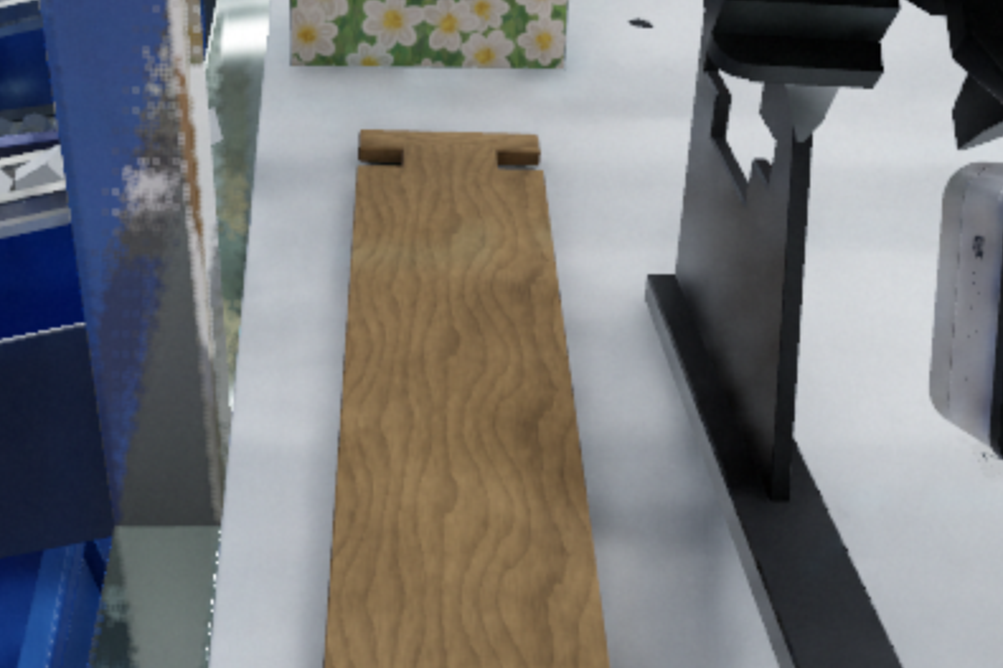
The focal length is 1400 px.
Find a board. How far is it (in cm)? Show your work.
Position in the image: (443, 351)
Endpoints: (340, 405), (573, 405)
Apparent size = 573 - 340 = 233 px
Physical size ~ 6.9 cm
Depth = focal length * physical size / apparent size = 1400 * 6.9 / 233 = 41.5 cm
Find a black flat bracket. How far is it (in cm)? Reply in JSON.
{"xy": [732, 341], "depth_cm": 39.6}
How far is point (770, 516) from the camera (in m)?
0.35
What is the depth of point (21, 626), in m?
0.95
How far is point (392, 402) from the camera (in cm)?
41.7
